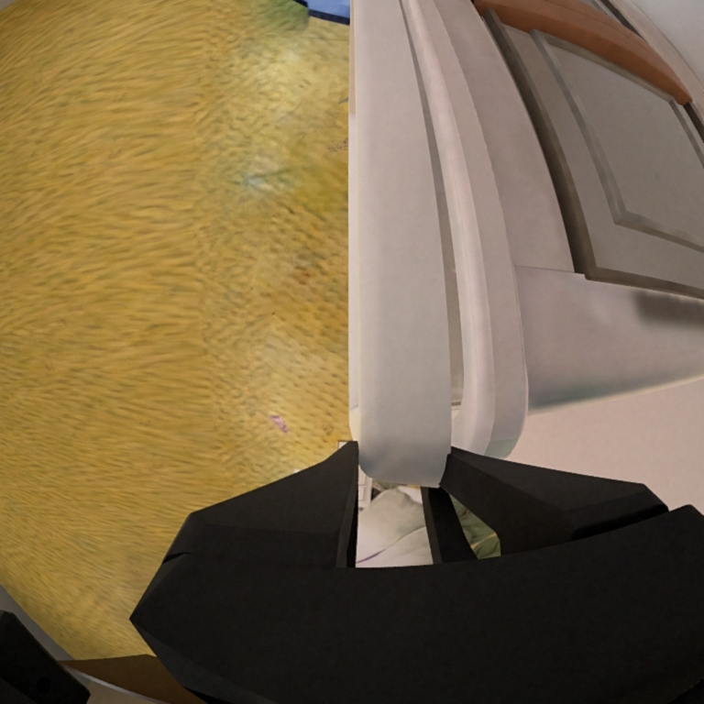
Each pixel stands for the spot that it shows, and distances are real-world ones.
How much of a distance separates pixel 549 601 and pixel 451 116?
0.395ft

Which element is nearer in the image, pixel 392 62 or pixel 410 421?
pixel 410 421

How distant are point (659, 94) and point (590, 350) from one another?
207 mm

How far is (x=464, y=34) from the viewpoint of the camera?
10.3 cm

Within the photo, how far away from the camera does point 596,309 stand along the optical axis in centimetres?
8.6

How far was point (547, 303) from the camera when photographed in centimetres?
8.5

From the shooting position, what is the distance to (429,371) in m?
0.083

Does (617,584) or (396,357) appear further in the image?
(396,357)

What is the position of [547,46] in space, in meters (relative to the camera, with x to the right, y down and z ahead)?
(0.095, -0.149, 0.109)

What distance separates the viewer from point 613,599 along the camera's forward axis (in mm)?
22

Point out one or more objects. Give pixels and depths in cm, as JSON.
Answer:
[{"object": "white plastic storage container", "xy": [676, 364], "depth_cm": 8.7}, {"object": "lidded container", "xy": [400, 197], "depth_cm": 9.1}]

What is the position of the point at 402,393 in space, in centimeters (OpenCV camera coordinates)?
(1.2, 1.0, 8.3)

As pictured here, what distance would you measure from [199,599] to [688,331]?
0.152 metres

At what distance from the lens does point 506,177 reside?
9.0cm

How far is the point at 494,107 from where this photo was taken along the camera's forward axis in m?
0.095

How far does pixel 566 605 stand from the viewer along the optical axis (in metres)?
0.024

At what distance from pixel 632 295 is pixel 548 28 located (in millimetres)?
151

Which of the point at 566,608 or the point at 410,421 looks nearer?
the point at 566,608
